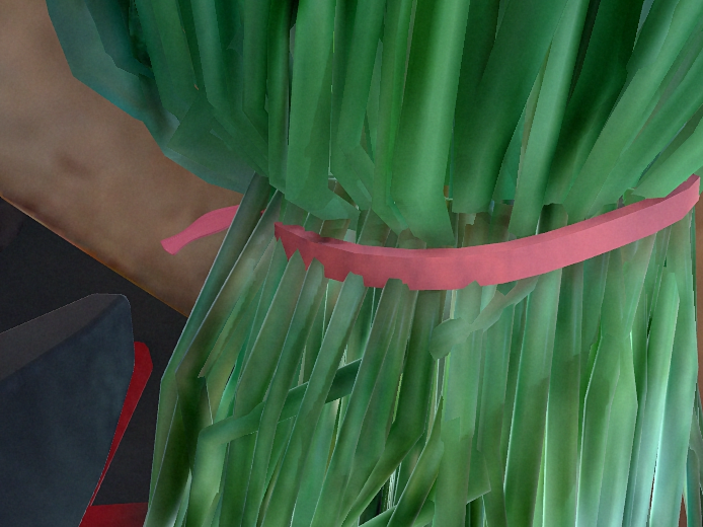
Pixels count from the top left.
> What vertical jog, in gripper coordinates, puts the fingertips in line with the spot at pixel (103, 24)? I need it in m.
up: 0.035m
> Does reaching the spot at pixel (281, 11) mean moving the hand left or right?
left
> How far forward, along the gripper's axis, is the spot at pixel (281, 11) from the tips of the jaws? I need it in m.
0.007m
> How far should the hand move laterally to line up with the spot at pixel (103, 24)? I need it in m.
left: 0.052m
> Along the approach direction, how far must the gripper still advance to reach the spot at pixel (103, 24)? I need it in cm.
2.8cm
